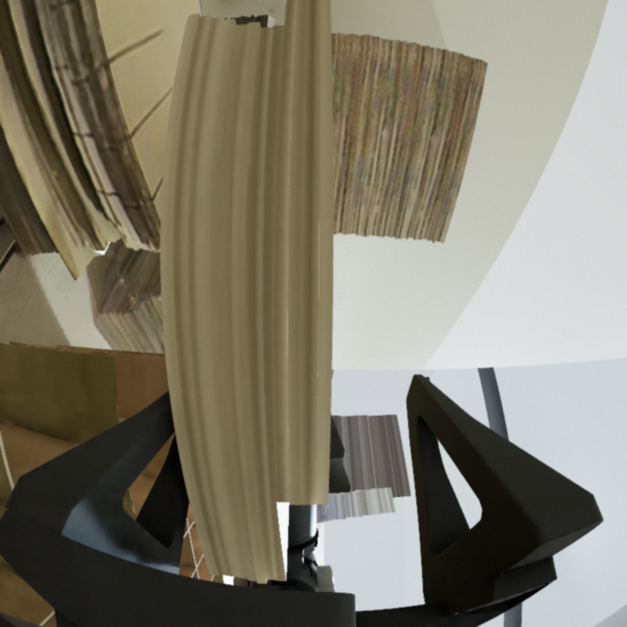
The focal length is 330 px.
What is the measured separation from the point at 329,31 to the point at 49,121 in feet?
0.682

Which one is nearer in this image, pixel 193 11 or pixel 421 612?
pixel 421 612

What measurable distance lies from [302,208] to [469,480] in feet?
0.249

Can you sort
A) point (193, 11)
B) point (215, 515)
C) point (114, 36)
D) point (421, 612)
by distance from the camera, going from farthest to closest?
1. point (193, 11)
2. point (114, 36)
3. point (215, 515)
4. point (421, 612)

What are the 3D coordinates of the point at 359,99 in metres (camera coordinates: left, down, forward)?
(-0.068, -0.316, 0.405)

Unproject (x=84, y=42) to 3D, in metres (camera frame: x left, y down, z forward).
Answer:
(0.128, -0.152, 0.104)

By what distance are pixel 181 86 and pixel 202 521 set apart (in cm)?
13.7

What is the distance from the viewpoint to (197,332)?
83mm

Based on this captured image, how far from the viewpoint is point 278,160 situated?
0.073m

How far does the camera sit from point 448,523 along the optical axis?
8.2 centimetres

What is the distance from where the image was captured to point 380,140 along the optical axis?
45.2cm

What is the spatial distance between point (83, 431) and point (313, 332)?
0.166 m

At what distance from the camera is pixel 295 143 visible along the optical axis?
0.241 feet

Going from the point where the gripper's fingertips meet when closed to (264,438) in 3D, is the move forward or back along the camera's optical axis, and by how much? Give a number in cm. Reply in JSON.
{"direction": "back", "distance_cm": 2.6}

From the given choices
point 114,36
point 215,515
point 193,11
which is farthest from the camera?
point 193,11

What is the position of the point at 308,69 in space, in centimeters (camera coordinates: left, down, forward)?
(0.2, -6.9, 7.4)

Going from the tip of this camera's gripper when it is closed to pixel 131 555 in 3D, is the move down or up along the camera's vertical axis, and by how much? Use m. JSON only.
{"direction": "down", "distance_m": 0.033}

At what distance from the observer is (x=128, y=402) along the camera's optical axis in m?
0.229

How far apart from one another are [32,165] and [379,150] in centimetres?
46.1

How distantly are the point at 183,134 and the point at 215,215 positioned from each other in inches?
1.04

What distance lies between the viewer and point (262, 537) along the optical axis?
3.66 inches

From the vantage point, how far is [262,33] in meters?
0.078

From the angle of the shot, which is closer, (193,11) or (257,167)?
(257,167)

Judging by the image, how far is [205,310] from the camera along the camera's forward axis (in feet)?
0.272

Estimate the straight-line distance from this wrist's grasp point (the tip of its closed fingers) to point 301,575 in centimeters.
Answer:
22.1

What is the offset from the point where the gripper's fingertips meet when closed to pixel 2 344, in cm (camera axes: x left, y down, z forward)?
(20.3, -0.6, 3.0)
